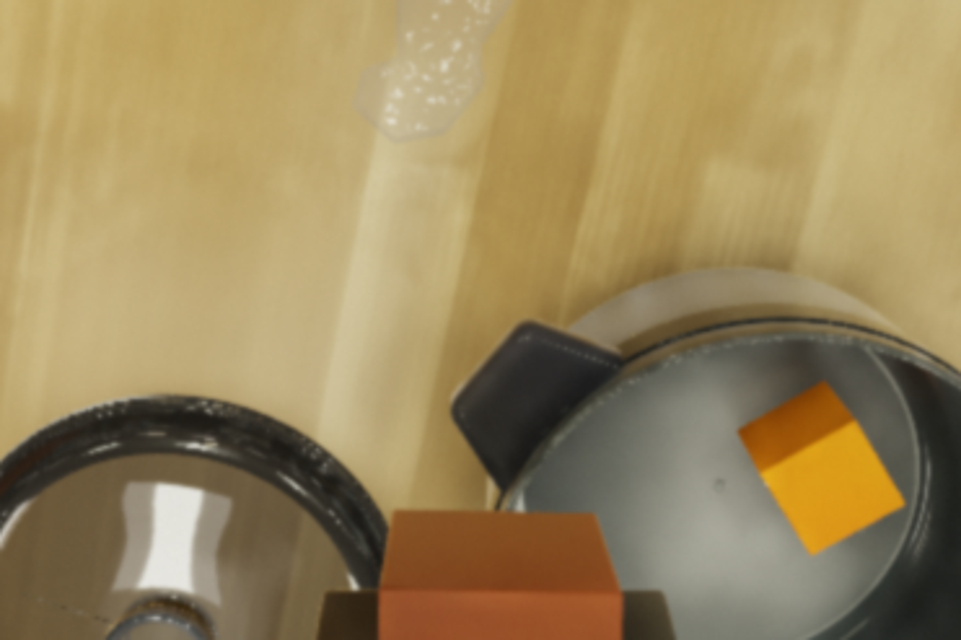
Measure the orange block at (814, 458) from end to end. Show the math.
Physical size ≈ 3.5 cm
Endpoints: (782, 404), (857, 530)
Size in the image = √((857 - 782)² + (530 - 404)²) = 147 px
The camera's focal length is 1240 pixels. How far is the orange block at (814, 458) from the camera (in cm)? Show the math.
Depth = focal length × physical size / size in the image = 1240 × 3.5 / 147 = 29.5 cm
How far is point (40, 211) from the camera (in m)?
0.306
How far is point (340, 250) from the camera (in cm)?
30.8
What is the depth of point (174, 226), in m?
0.307
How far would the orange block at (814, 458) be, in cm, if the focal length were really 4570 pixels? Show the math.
Depth = focal length × physical size / size in the image = 4570 × 3.5 / 147 = 108.8 cm
